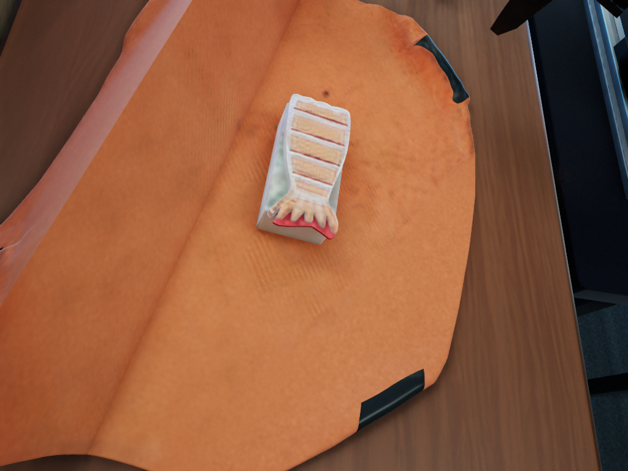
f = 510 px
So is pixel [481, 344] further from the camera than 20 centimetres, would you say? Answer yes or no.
yes
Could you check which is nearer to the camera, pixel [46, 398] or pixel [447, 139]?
pixel [46, 398]
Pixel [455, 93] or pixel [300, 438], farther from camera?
pixel [455, 93]
